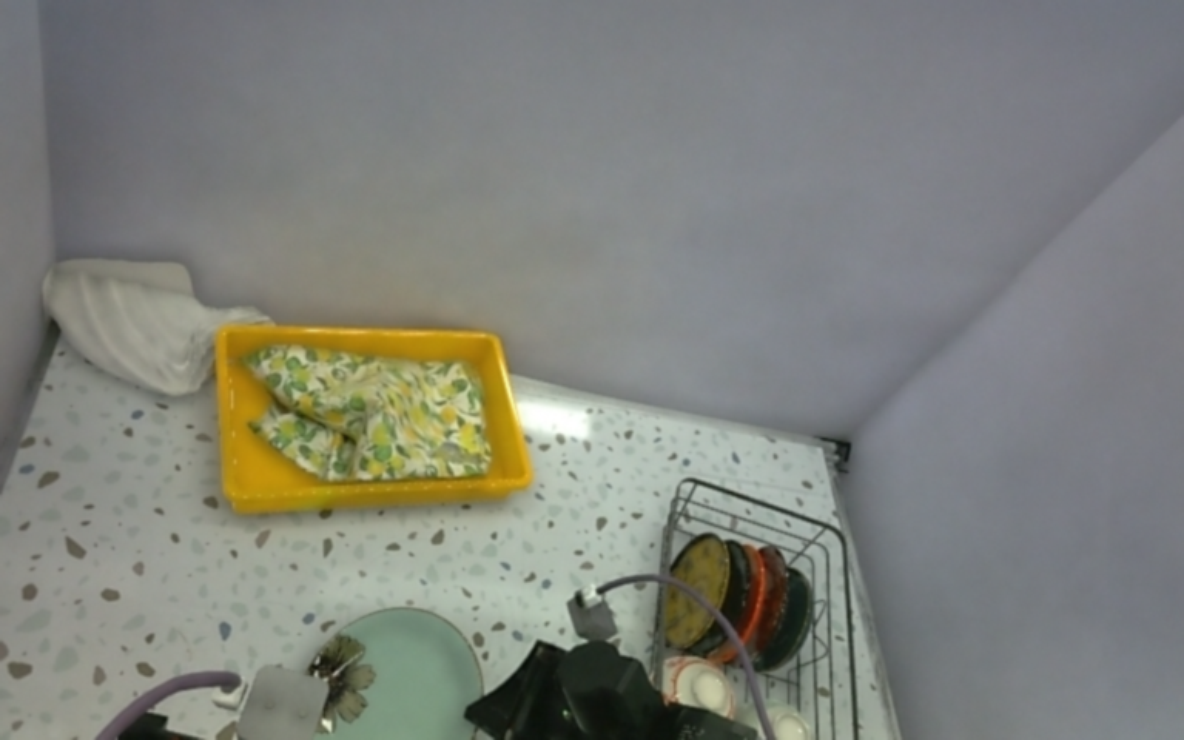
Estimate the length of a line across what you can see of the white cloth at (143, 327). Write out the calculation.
True size ≈ 15.4 cm
Edges: (115, 376), (180, 265)
Size in the image = √((180 − 115)² + (376 − 265)²) = 129 px
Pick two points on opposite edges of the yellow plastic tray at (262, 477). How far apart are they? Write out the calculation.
True size ≈ 37.5 cm
Edges: (218, 420), (516, 405)
Size in the image = √((516 − 218)² + (420 − 405)²) = 298 px
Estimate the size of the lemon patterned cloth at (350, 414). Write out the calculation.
True size ≈ 28.2 cm
Edges: (265, 414), (485, 414)
Size in the image = 485 − 265 = 220 px
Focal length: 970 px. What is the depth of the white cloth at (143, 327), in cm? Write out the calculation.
Depth = focal length × true size / size in the image = 970 × 15.4 / 129 = 115.8 cm
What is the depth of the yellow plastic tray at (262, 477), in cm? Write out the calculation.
Depth = focal length × true size / size in the image = 970 × 37.5 / 298 = 122.1 cm
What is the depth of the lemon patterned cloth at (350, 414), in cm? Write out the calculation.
Depth = focal length × true size / size in the image = 970 × 28.2 / 220 = 124.3 cm
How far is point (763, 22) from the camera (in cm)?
98.0
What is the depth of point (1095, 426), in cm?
113.3
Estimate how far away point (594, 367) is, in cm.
141.9
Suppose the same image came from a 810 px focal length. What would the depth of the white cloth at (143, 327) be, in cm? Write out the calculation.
Depth = focal length × true size / size in the image = 810 × 15.4 / 129 = 96.7 cm
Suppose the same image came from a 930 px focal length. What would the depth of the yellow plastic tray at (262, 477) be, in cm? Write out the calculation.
Depth = focal length × true size / size in the image = 930 × 37.5 / 298 = 117.0 cm
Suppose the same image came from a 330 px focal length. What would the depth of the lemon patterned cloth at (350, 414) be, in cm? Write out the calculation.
Depth = focal length × true size / size in the image = 330 × 28.2 / 220 = 42.3 cm
